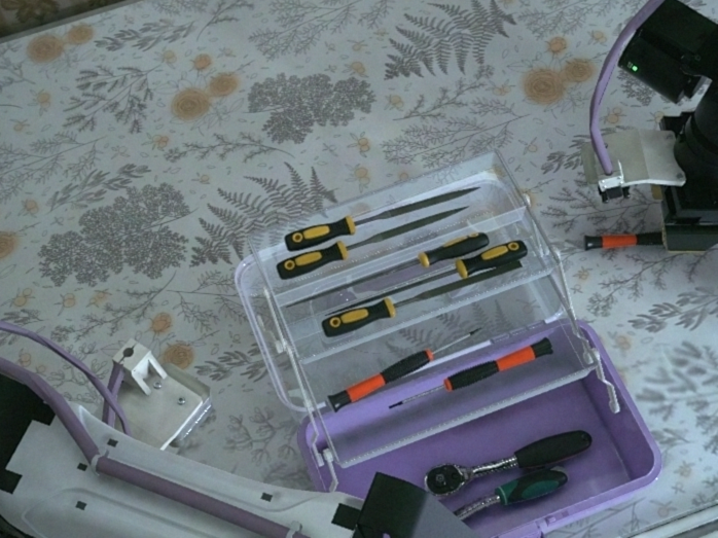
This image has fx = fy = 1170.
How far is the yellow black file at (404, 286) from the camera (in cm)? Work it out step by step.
Physical size ≈ 16.8 cm
Endpoints: (334, 310), (526, 246)
Size in the image = √((526 - 334)² + (310 - 246)²) = 202 px
Distance = focal length · physical size / size in the image = 1170 · 16.8 / 202 = 97.3 cm
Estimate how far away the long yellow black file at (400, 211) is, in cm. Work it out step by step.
Physical size ≈ 17.5 cm
Endpoints: (285, 244), (478, 189)
Size in the image = √((478 - 285)² + (244 - 189)²) = 201 px
Distance = focal length · physical size / size in the image = 1170 · 17.5 / 201 = 101.9 cm
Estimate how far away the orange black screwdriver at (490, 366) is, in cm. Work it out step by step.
Physical size ≈ 13.8 cm
Endpoints: (395, 403), (551, 344)
Size in the image = √((551 - 395)² + (403 - 344)²) = 167 px
Distance = focal length · physical size / size in the image = 1170 · 13.8 / 167 = 96.7 cm
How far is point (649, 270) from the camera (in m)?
1.092
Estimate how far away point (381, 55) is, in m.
1.231
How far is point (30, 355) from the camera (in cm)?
108.4
